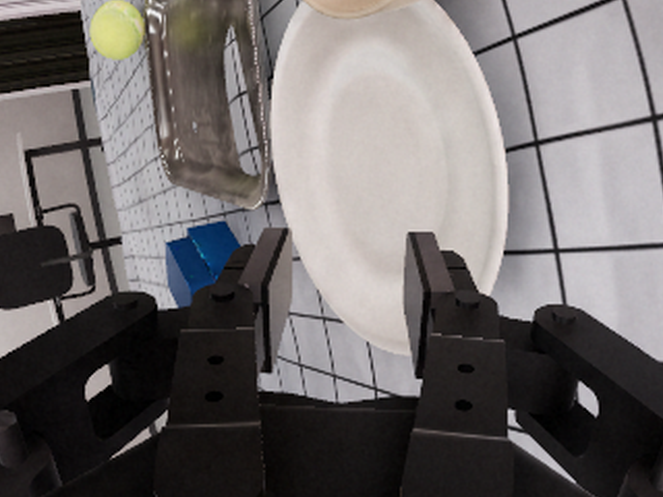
- What is the depth value of point column 539, row 1?
- Estimated at 18.0 cm.
- Is the silver tray at column 191, row 32 in excess of 100 cm from the lens?
- No.
- Let me know the depth of the yellow green tennis ball at column 110, row 30.
- Depth: 56.2 cm.
- Which is the more distant of point column 305, row 83 and point column 164, row 330?
- The more distant is point column 305, row 83.
- Compared with point column 463, row 137, is point column 326, row 79 farther from the camera?
- Yes.
- closer one? point column 427, row 322 / point column 593, row 268
- Point column 427, row 322.
- how far away is the silver tray at column 191, row 32 from point column 427, row 322
- That's roughly 41.4 cm.
